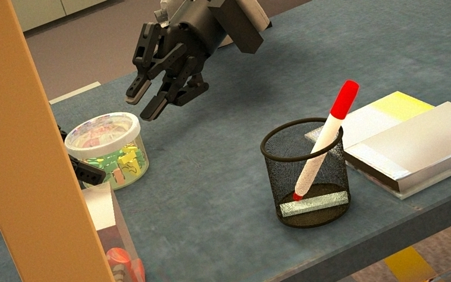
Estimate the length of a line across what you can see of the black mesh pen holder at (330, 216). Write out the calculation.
Actual span ≈ 8.3 cm
Edges: (270, 182), (345, 164)
Span in pixels = √((345 − 270)² + (182 − 164)²) = 77 px
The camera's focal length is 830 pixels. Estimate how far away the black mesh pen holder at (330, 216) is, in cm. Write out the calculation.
Distance = focal length × actual span ÷ span in pixels = 830 × 8.3 ÷ 77 = 89.5 cm
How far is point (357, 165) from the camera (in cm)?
93.8
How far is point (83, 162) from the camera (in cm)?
102.6
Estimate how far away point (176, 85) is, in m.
1.120
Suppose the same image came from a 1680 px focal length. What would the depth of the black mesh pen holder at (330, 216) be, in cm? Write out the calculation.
Distance = focal length × actual span ÷ span in pixels = 1680 × 8.3 ÷ 77 = 181.1 cm
